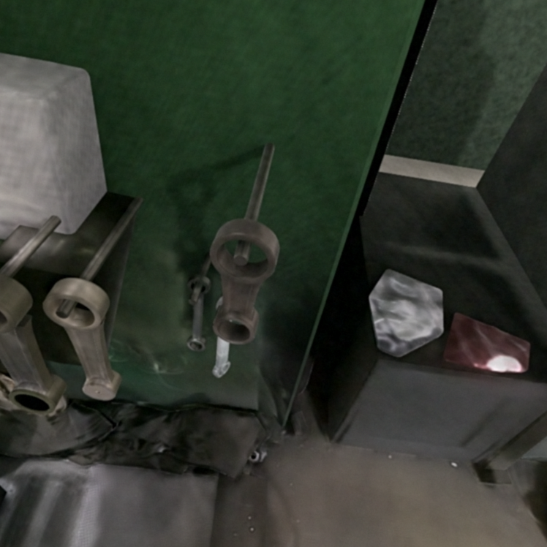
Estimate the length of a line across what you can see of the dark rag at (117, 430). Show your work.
Physical size ≈ 8.5 cm
Opposite edges: (114, 464), (120, 403)
Apparent size = √((120 - 114)² + (464 - 403)²) = 61 px
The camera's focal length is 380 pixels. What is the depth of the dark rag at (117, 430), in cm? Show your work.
Distance from the camera = focal length · physical size / apparent size = 380 · 8.5 / 61 = 53.0 cm
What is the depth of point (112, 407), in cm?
58.2
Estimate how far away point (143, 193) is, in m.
0.333
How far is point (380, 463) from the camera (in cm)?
59.8
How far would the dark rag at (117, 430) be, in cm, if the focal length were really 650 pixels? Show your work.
Distance from the camera = focal length · physical size / apparent size = 650 · 8.5 / 61 = 90.6 cm
